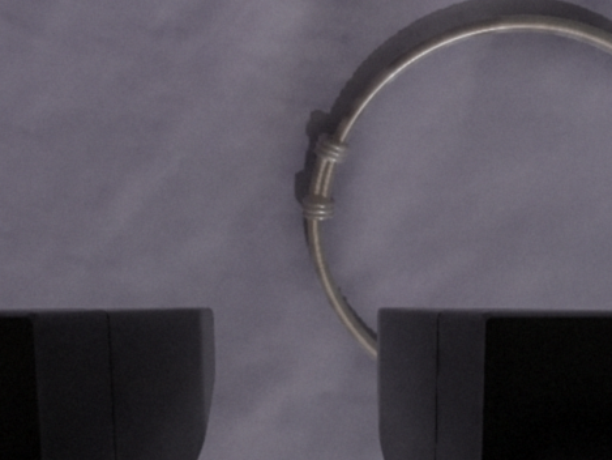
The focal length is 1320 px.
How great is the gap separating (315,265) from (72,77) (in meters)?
0.054

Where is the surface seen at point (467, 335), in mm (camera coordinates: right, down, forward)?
(14, 9, 116)

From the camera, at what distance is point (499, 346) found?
109 millimetres

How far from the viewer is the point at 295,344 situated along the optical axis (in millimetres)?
247

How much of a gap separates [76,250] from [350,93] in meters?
0.058

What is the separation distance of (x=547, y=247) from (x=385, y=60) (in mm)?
45

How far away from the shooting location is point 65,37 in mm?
232

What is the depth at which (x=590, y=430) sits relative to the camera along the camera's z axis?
108mm

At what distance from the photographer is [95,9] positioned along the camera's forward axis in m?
0.230

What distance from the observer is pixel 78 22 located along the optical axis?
231 mm

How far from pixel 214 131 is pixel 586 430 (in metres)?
0.138

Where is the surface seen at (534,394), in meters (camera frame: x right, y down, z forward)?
(0.019, 0.014, 0.110)

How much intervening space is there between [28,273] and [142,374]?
0.107 metres

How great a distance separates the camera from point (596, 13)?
22.8 centimetres

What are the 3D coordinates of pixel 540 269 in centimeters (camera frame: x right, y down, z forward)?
(4.3, 0.7, 24.1)

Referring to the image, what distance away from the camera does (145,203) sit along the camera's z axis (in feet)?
0.787

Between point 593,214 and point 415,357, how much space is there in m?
0.106

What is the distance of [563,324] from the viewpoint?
0.108 m
